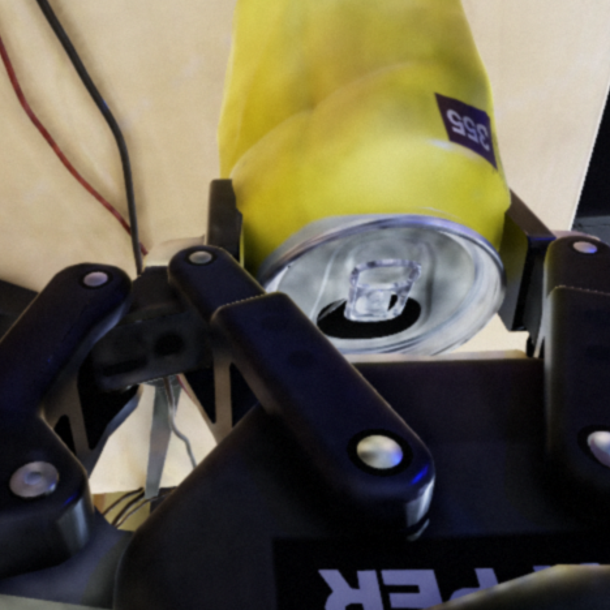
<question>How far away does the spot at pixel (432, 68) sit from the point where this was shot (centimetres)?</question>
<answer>14.5 cm</answer>
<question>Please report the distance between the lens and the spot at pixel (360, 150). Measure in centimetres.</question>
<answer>12.8 cm</answer>
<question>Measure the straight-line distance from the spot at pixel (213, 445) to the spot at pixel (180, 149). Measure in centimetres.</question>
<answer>38.8 cm</answer>
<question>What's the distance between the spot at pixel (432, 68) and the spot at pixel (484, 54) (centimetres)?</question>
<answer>21.3 cm</answer>
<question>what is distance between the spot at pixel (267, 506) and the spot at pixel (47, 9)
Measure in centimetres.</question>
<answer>28.2 cm</answer>
